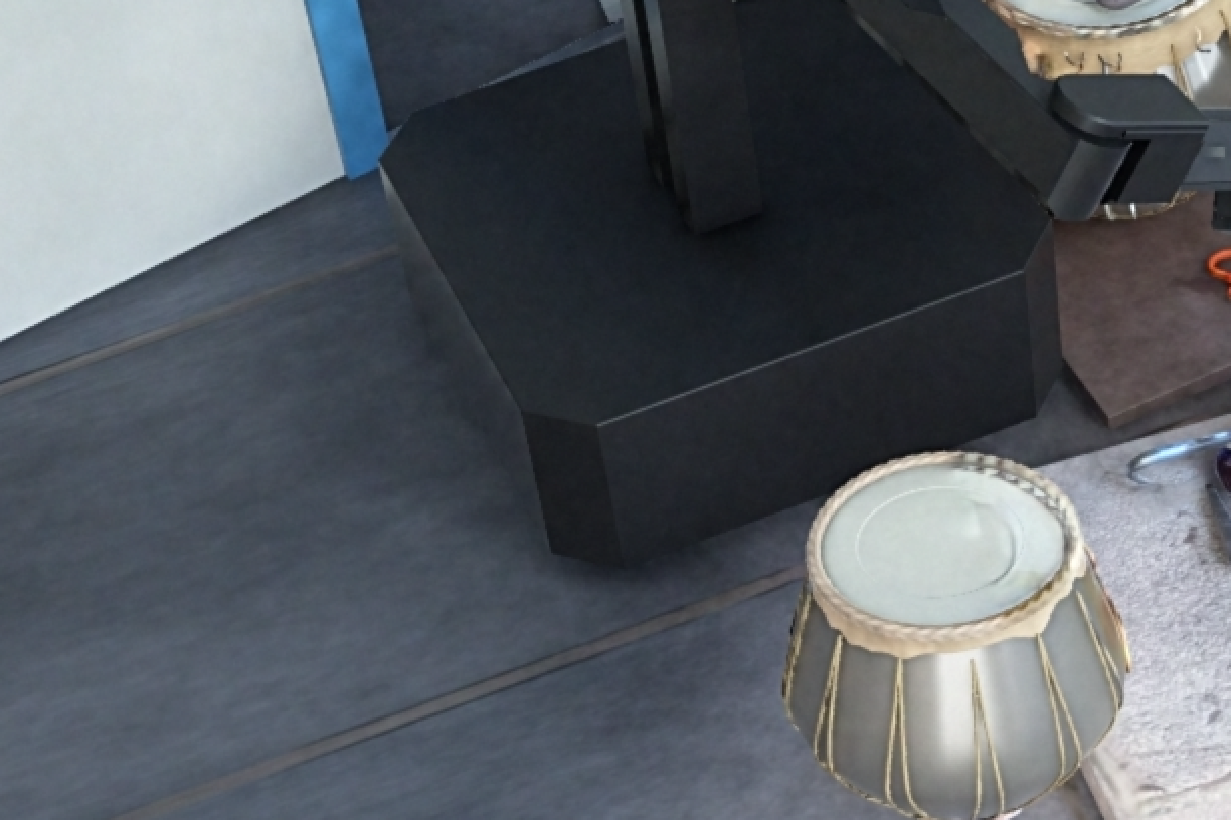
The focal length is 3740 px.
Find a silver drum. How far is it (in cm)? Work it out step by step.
Pixel: (922, 565)
Opposite edges: (794, 609), (1126, 673)
Size in the image = √((1126 − 794)² + (673 − 609)²) = 338 px
Actual size ≈ 32.3 cm
Depth = focal length × actual size / size in the image = 3740 × 32.3 / 338 = 357.4 cm
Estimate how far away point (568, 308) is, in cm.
397.5
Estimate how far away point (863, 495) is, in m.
3.600
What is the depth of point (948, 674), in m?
3.472
